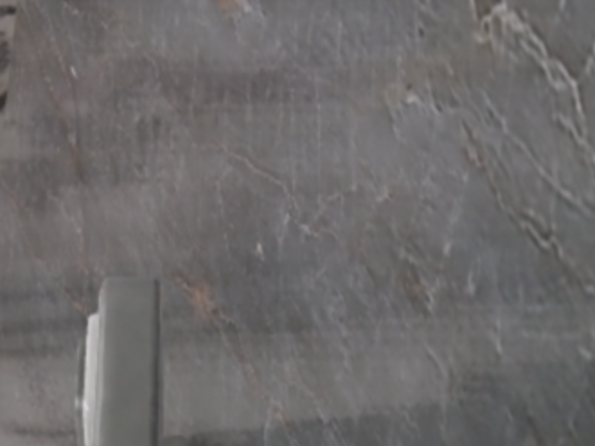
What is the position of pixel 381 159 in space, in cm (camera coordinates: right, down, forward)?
(1.9, -1.5, 36.9)

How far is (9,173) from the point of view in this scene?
2.470 feet

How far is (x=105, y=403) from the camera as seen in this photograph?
7.04 inches

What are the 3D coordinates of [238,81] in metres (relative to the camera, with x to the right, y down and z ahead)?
(-0.017, -0.040, 0.453)

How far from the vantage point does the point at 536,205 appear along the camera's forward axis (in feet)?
1.007

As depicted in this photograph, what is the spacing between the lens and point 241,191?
45.7 cm

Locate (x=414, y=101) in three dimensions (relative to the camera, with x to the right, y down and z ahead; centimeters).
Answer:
(2.5, -2.7, 35.1)

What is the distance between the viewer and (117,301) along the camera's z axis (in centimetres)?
19.0

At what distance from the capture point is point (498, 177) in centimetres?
32.0

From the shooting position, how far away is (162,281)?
537 mm

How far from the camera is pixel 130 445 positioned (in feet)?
0.574

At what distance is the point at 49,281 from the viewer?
0.695 m
